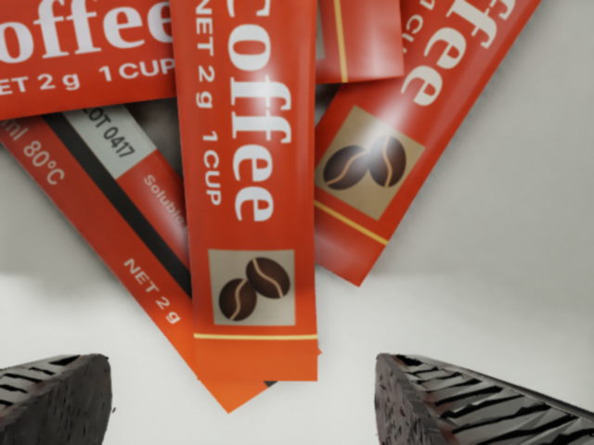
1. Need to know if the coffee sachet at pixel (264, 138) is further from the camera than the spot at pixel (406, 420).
Yes
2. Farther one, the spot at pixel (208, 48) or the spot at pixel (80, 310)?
spot at pixel (80, 310)
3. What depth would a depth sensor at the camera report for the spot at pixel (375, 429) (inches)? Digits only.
5.5
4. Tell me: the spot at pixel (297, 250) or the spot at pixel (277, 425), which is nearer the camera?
spot at pixel (297, 250)
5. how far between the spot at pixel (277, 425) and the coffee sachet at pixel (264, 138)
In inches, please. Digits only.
2.7
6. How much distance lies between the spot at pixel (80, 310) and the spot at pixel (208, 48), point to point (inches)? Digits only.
2.5
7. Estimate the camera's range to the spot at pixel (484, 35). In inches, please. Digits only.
4.4
